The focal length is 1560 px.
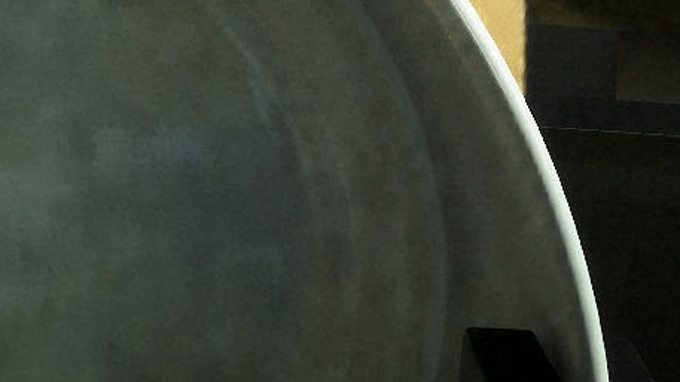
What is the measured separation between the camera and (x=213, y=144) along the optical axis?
0.691 feet

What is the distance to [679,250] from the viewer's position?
6.394ft

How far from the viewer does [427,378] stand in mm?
211

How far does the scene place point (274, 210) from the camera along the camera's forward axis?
0.212 metres

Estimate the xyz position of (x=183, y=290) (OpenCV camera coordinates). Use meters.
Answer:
(-0.022, 0.014, 0.217)

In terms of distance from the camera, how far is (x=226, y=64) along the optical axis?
0.207 meters

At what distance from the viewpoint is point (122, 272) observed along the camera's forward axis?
217mm

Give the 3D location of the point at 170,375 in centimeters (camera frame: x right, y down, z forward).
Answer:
(-2.4, 2.6, 22.1)

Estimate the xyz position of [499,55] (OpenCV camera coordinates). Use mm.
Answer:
(14, -12, 138)

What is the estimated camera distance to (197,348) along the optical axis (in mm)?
219

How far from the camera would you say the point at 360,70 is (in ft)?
0.666

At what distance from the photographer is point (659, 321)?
1.980 metres

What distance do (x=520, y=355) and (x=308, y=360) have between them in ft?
0.205
